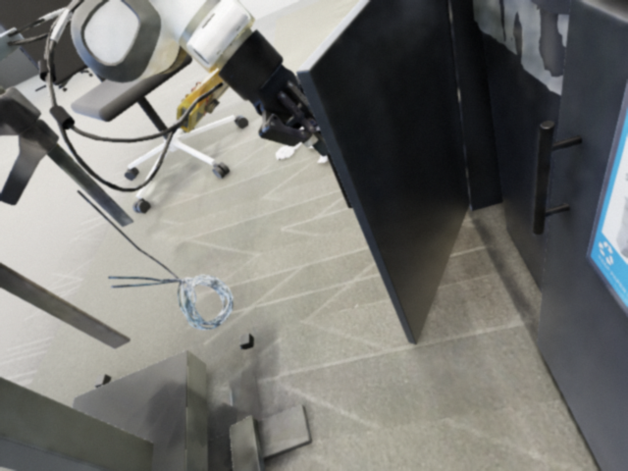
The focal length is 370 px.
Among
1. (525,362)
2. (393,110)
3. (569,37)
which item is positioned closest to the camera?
(569,37)

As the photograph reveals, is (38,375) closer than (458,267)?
No

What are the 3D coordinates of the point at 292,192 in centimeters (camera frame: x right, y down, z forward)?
(-8.2, -16.6, 144.1)

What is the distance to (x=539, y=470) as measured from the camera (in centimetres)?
64.2

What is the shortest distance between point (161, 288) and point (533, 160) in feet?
3.94

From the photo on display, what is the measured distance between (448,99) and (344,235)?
20.71 inches

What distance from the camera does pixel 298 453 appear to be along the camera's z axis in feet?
2.62

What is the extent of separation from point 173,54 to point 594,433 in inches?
32.47

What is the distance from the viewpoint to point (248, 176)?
164.1 cm

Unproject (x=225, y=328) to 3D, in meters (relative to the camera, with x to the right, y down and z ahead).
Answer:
(-0.264, 0.276, 1.105)

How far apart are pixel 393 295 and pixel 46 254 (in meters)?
1.87

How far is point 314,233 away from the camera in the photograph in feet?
4.08

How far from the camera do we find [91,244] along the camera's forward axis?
175.0 centimetres

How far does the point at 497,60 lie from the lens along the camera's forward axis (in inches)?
24.77

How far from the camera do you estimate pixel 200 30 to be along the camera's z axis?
40.6 centimetres

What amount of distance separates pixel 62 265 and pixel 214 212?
0.81m

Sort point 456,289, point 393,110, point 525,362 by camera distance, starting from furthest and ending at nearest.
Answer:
point 456,289 → point 525,362 → point 393,110

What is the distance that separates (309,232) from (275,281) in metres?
0.21

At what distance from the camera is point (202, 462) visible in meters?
0.81

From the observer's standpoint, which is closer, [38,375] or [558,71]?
[558,71]

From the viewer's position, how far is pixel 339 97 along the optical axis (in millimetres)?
455

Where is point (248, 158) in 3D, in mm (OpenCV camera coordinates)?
(-307, -363, 1749)
